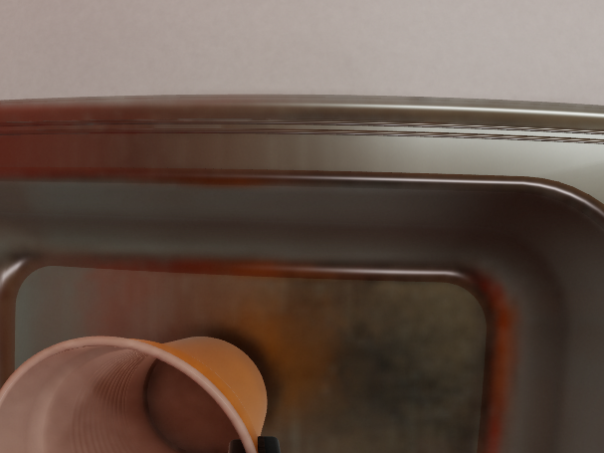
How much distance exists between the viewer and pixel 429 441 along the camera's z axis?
291 mm

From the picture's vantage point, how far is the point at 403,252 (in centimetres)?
28.7

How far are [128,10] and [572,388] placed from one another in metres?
0.22

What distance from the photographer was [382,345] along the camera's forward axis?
295 mm

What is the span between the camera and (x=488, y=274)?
288mm

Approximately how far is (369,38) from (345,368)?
16.0cm

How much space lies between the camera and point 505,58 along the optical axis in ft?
0.64

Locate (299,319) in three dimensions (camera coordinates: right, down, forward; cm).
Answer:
(-0.1, 4.3, 29.8)

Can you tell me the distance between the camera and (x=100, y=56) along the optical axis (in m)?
0.20

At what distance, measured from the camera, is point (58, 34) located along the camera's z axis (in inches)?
8.04

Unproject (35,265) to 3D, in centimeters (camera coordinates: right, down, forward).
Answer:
(-13.5, 2.0, 30.8)

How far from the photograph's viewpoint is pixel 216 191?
0.689 feet

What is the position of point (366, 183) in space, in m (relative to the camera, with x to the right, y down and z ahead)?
(0.020, -0.013, 0.193)

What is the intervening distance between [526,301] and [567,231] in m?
0.07

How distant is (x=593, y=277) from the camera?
8.57 inches
